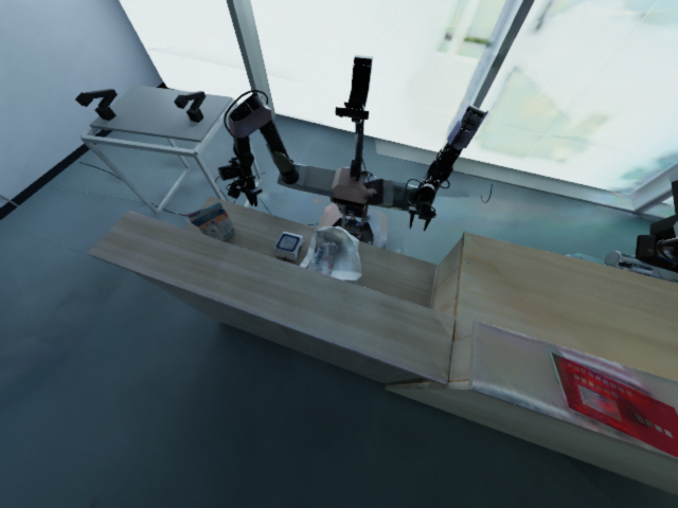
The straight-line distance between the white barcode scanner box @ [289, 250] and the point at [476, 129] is 81 centimetres.
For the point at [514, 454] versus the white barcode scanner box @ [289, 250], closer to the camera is the white barcode scanner box @ [289, 250].
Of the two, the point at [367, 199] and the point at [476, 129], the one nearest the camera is the point at [476, 129].
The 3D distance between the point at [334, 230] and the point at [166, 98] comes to 158 centimetres.
